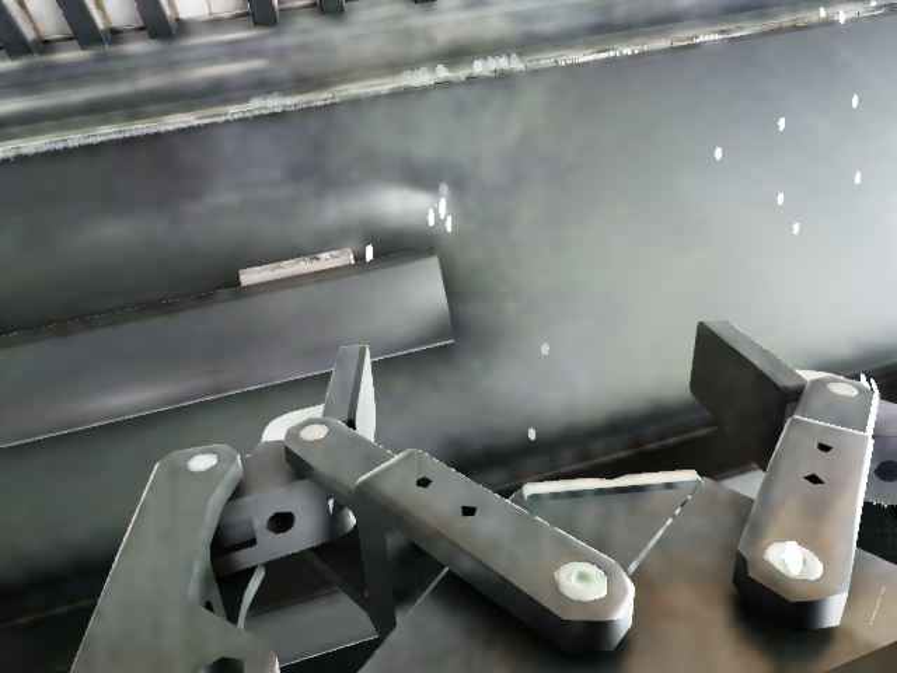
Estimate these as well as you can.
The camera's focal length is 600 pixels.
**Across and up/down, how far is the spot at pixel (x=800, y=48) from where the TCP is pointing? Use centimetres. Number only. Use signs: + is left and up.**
-13.6, 8.0

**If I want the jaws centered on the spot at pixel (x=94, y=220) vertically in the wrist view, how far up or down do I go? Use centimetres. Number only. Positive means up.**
2.3

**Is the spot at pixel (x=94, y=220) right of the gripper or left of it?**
left

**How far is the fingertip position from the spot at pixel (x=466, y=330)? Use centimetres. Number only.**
7.5

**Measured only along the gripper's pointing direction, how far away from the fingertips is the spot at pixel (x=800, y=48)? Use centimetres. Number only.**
11.7

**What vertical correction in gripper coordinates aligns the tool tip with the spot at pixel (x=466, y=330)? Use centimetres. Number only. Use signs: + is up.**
-2.5

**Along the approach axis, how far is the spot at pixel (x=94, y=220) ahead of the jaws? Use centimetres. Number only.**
6.6

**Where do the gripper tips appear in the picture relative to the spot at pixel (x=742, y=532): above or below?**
above

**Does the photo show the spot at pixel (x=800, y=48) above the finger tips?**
yes

